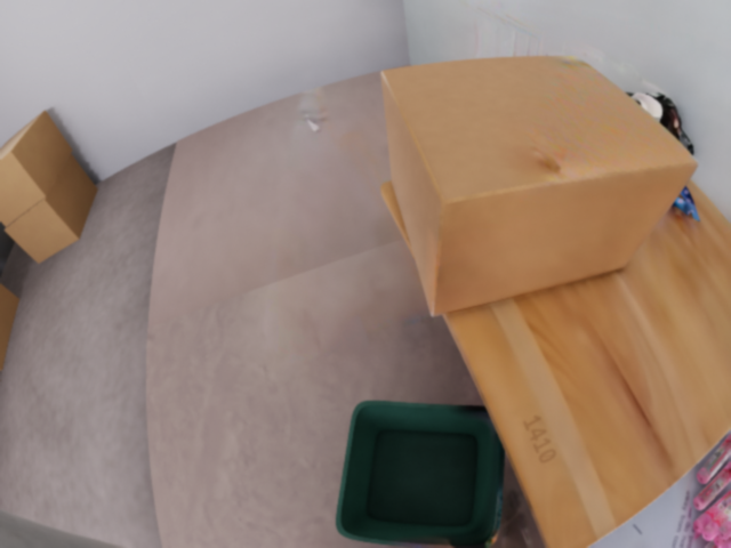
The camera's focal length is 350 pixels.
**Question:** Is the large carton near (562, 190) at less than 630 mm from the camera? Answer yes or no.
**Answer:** Yes

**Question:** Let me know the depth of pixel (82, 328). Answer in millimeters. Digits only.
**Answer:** 1330

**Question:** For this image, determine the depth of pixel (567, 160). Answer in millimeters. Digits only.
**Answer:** 320

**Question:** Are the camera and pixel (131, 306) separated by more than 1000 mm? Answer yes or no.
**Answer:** Yes

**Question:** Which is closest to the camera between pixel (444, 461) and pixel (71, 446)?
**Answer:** pixel (444, 461)

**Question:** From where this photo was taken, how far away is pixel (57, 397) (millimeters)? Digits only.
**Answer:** 1124

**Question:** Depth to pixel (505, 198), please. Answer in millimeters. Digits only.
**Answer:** 315

